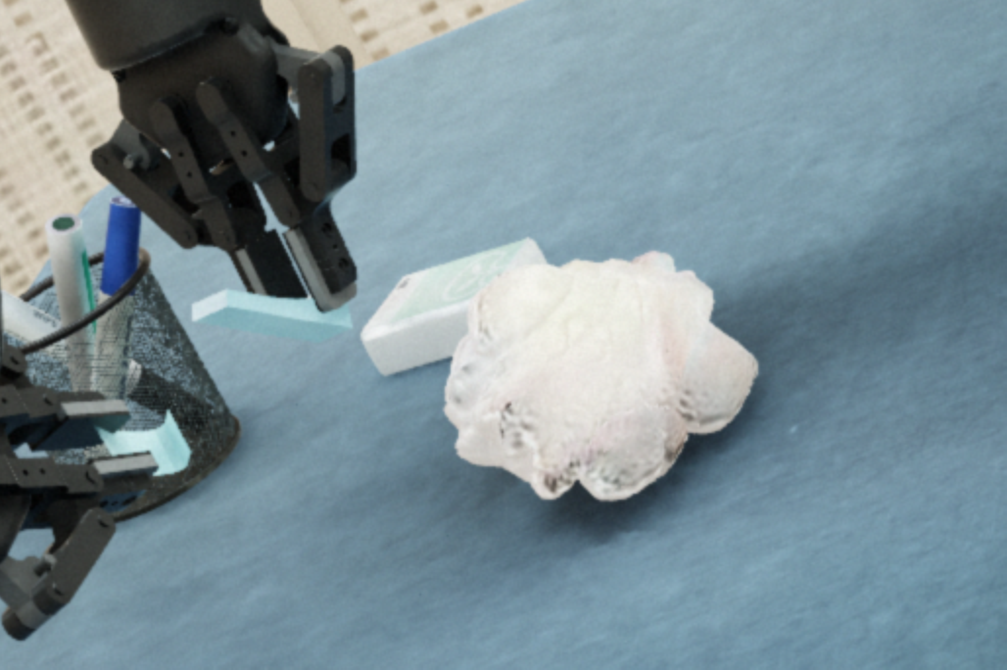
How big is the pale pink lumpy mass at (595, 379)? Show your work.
True size ≈ 12.4 cm
Endpoints: (444, 396), (756, 362)
Size in pixels = sqrt((756 - 444)^2 + (396 - 362)^2) = 314 px
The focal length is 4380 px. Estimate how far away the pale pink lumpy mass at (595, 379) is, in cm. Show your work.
Depth = focal length * true size / size in pixels = 4380 * 12.4 / 314 = 173.0 cm
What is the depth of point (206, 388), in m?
1.982
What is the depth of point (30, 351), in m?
1.940
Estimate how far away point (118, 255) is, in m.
1.951
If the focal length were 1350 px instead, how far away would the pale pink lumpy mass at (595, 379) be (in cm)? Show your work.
Depth = focal length * true size / size in pixels = 1350 * 12.4 / 314 = 53.3 cm
